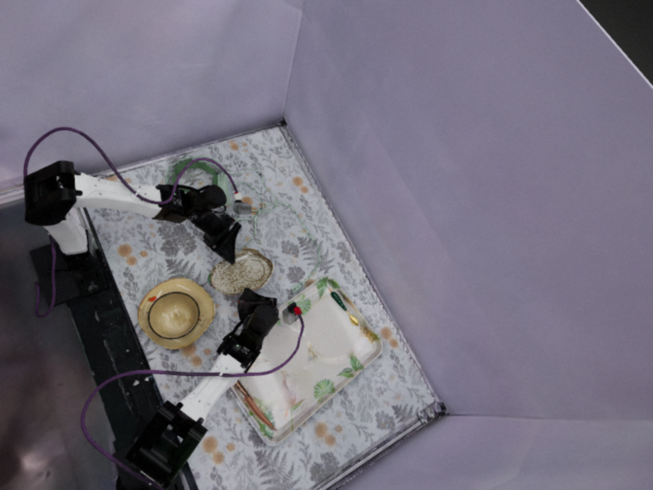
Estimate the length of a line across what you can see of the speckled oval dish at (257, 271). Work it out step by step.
Physical size ~ 17.4 cm
Edges: (214, 288), (269, 259)
Apparent size = sqrt((269 - 214)**2 + (288 - 259)**2) = 62 px
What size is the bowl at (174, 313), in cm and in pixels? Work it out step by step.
Physical size ~ 12.8 cm
Edges: (157, 299), (190, 332)
Apparent size = sqrt((190 - 157)**2 + (332 - 299)**2) = 47 px
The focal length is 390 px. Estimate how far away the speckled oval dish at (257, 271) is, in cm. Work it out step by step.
Depth = focal length * physical size / apparent size = 390 * 17.4 / 62 = 109.5 cm
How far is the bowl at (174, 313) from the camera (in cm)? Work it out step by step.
Depth = focal length * physical size / apparent size = 390 * 12.8 / 47 = 106.2 cm
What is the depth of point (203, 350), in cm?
113.2
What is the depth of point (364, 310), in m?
1.292
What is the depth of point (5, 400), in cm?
98.7
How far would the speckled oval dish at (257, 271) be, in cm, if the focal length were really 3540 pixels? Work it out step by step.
Depth = focal length * physical size / apparent size = 3540 * 17.4 / 62 = 993.5 cm
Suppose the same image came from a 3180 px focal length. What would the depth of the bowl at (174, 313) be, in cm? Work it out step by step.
Depth = focal length * physical size / apparent size = 3180 * 12.8 / 47 = 866.0 cm
